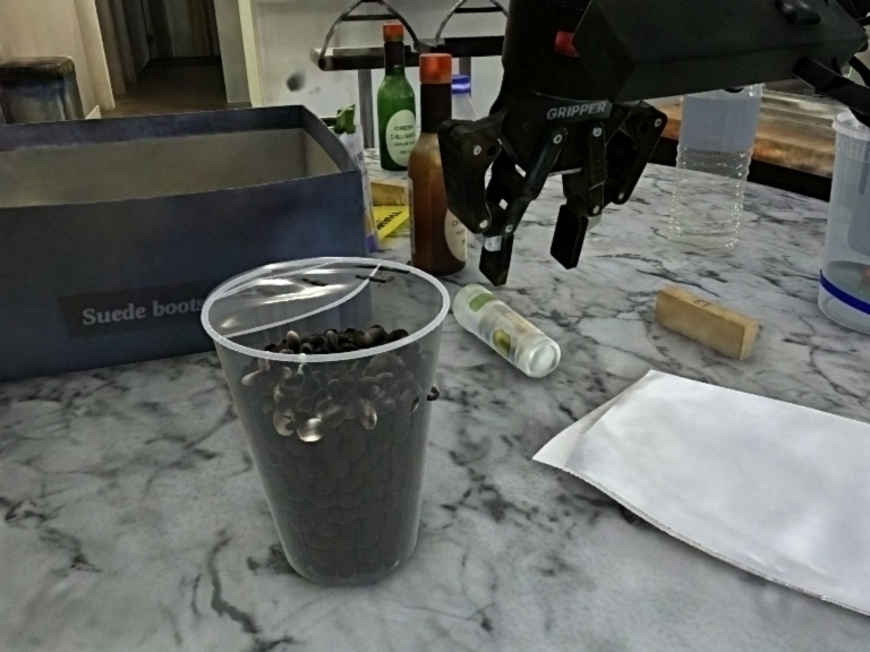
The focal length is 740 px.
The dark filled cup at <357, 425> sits 10.6 in from the camera.
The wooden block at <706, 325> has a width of 1.1 in.
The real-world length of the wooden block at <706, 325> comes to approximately 3.0 in.
